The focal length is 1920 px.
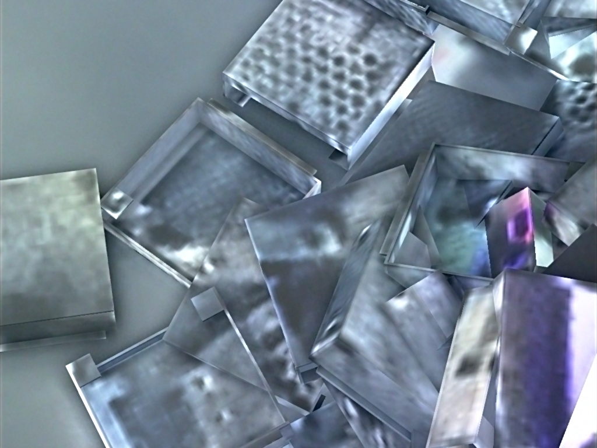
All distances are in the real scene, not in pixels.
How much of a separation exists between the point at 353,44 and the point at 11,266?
113mm

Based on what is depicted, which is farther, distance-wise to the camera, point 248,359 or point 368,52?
point 368,52

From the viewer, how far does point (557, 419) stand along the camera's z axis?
0.40 m

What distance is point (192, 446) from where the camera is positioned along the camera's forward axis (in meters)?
0.48

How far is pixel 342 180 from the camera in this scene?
1.702ft

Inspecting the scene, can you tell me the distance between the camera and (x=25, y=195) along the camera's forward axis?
504 millimetres

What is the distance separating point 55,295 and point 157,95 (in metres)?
0.07

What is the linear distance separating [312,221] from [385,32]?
0.258ft

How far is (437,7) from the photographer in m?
0.52

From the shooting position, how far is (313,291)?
18.37 inches

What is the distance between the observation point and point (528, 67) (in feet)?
1.77

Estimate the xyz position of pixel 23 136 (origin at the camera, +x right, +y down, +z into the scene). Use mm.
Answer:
(-75, -24, 527)

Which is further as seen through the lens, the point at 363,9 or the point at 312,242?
the point at 363,9

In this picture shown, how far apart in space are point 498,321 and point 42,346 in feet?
0.46

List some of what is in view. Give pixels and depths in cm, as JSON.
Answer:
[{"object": "shallow grey metal box", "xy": [333, 67], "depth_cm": 52.5}]

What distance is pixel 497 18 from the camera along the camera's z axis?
50.5 centimetres

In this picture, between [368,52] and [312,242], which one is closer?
[312,242]

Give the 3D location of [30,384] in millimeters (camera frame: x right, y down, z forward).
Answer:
(-69, 41, 492)
